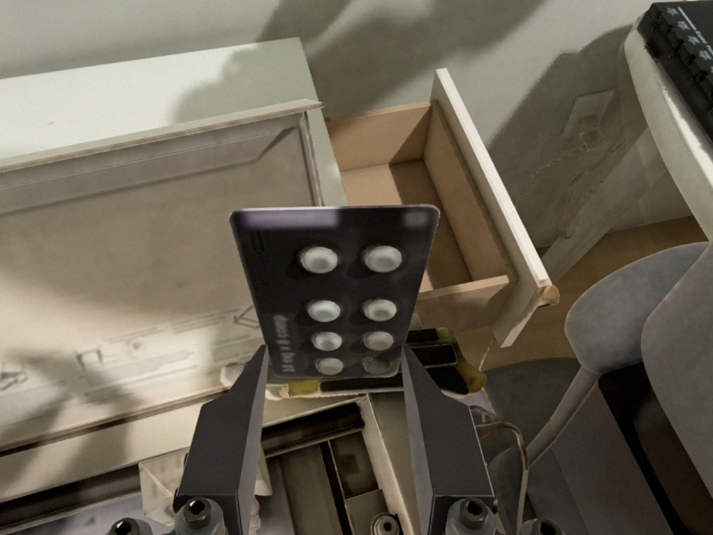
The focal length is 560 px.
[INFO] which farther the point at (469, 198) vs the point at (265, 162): point at (469, 198)
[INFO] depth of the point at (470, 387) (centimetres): 35
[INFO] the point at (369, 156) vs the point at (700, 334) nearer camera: point at (700, 334)
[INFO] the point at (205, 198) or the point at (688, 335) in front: point at (688, 335)
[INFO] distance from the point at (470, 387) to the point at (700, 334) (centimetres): 13
